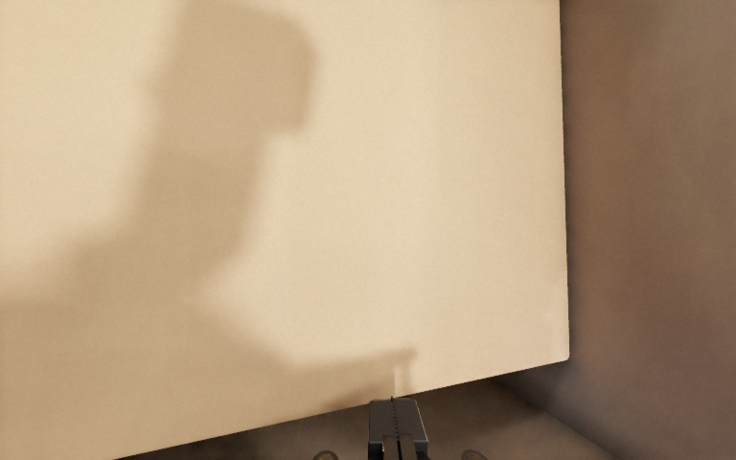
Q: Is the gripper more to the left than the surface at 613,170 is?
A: Yes.
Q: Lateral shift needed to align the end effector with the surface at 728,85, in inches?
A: 5.4 in to the right.
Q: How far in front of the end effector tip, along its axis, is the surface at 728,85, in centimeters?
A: 0.9 cm.
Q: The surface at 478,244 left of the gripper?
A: No.
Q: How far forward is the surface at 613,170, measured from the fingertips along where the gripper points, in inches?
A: 1.6 in.
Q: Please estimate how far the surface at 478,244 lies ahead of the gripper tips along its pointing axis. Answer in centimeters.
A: 3.4 cm.
